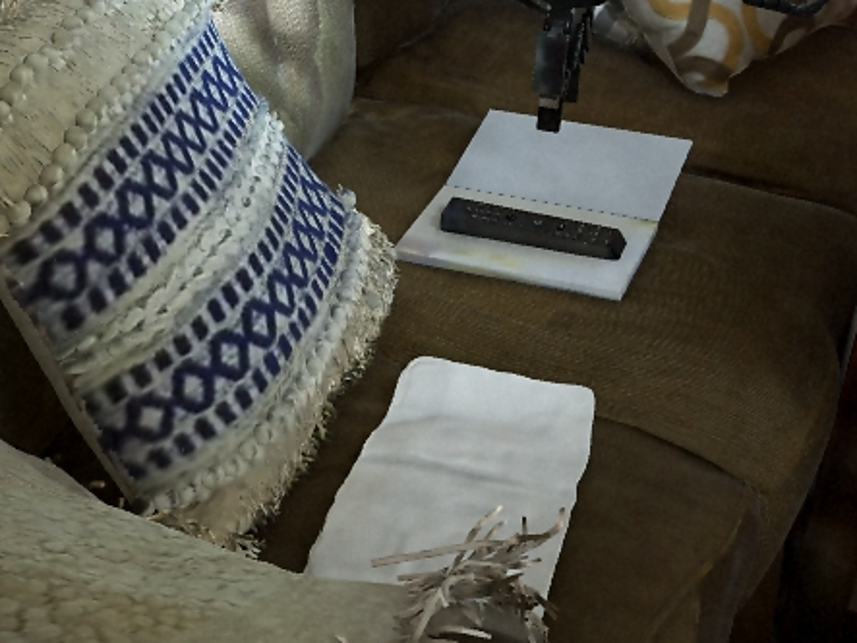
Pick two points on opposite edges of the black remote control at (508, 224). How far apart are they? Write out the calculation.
Real span ≈ 18.2 cm
Opposite edges: (442, 213), (626, 245)
Span in pixels = √((626 − 442)² + (245 − 213)²) = 187 px
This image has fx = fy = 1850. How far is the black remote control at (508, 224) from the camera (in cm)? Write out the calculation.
Distance = focal length × real span / span in pixels = 1850 × 18.2 / 187 = 180.1 cm
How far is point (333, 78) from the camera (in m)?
1.95
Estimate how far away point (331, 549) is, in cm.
135.1
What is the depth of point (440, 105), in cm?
216.7
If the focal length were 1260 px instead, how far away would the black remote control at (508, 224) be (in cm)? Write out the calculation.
Distance = focal length × real span / span in pixels = 1260 × 18.2 / 187 = 122.6 cm
